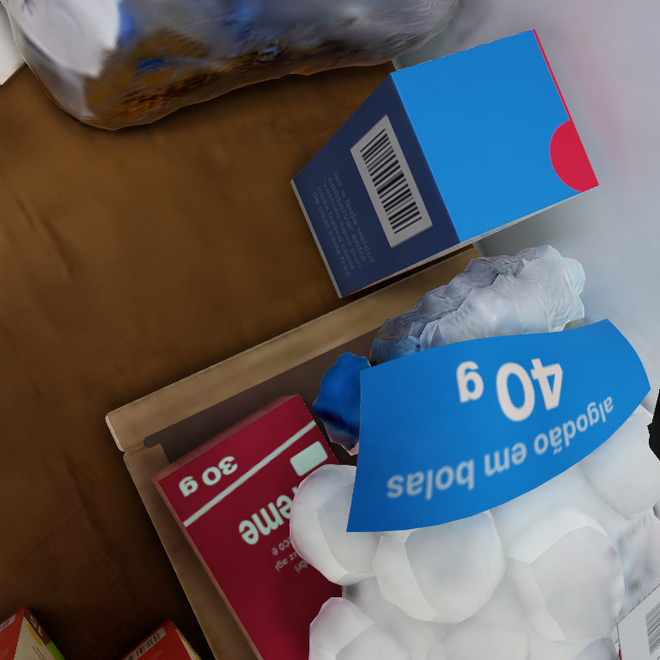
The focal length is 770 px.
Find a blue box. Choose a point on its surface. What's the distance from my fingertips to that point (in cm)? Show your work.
Where the fingertips would meet: pixel (310, 335), depth ≈ 9.4 cm
Blue box: pixel (363, 212), depth ≈ 25.8 cm
Forward = object depth - fingertip depth = 25.8 - 9.4 = 16.4 cm
Right of the fingertips ≈ 1.4 cm
Down from the fingertips ≈ -4.0 cm
Total distance = sqrt(forward^2 + right^2 + down^2) = sqrt(16.4^2 + 1.4^2 + (-4.0)^2) = 16.9 cm
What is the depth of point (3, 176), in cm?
27.2
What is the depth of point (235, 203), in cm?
29.9
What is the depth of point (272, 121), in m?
0.308
